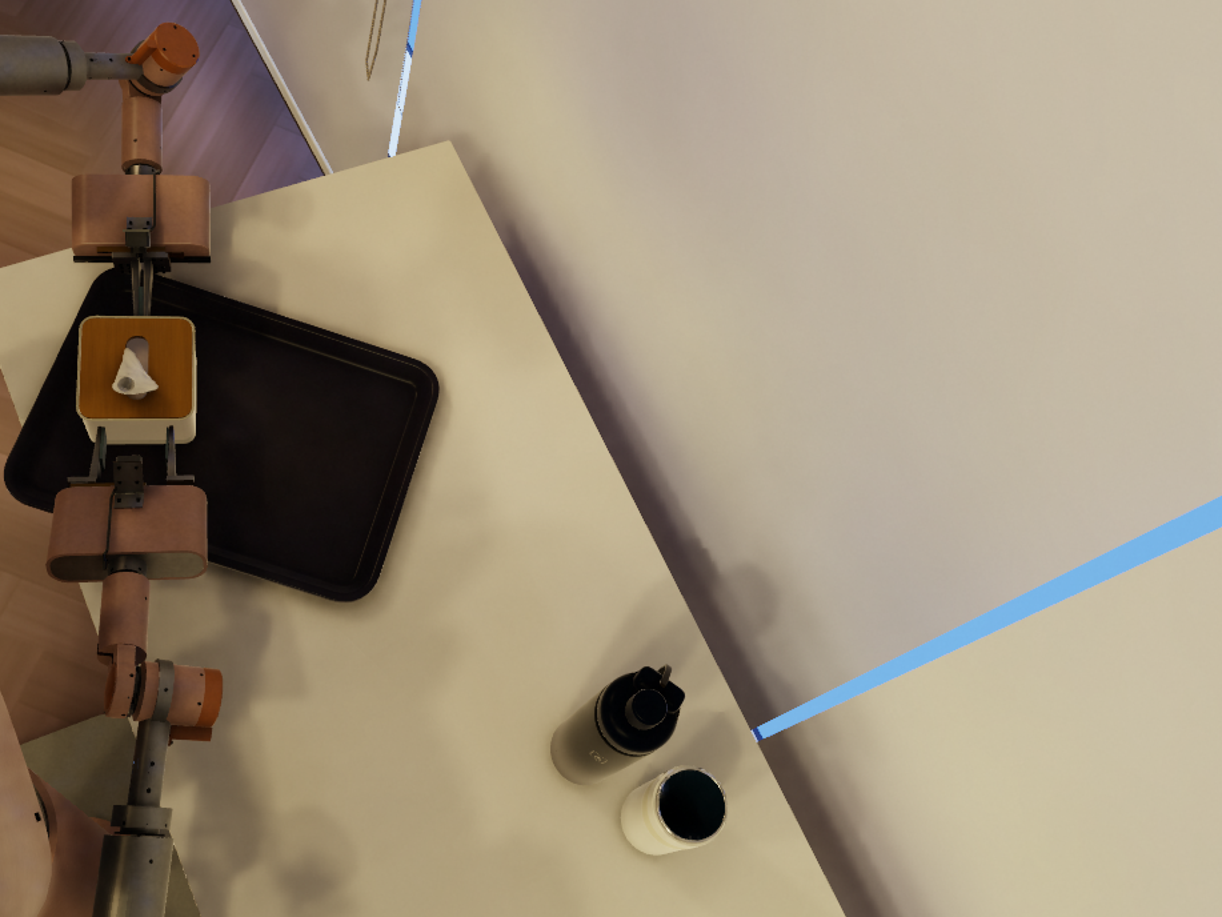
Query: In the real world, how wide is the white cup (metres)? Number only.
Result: 0.07
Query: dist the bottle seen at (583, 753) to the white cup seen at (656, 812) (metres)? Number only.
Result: 0.09
